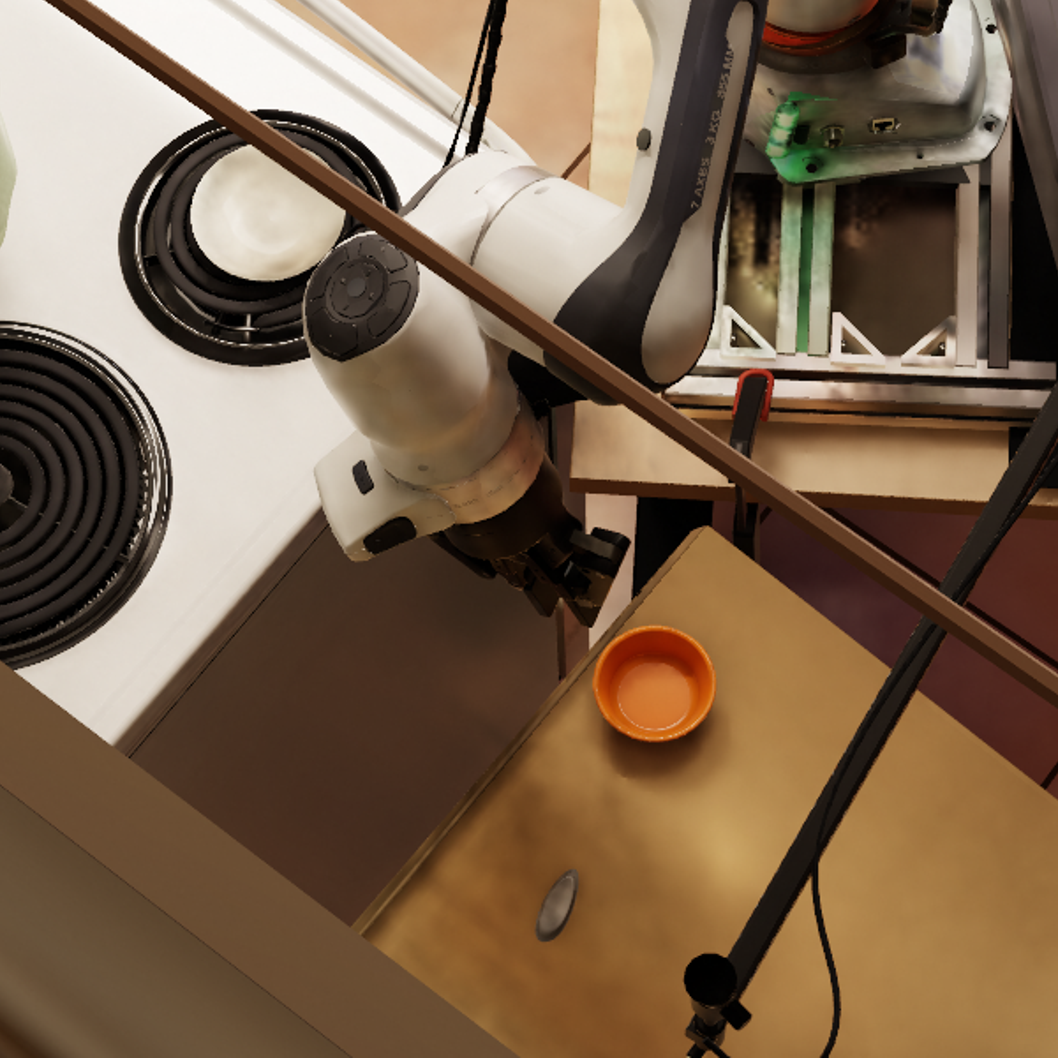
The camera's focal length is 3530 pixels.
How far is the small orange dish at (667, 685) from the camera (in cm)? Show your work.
Actual size ~ 7.7 cm
Edges: (592, 684), (715, 684)
Apparent size = 715 - 592 = 123 px
Depth = focal length * actual size / apparent size = 3530 * 7.7 / 123 = 221.0 cm
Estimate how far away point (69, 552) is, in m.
2.256
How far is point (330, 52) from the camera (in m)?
2.421
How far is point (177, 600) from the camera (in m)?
2.258
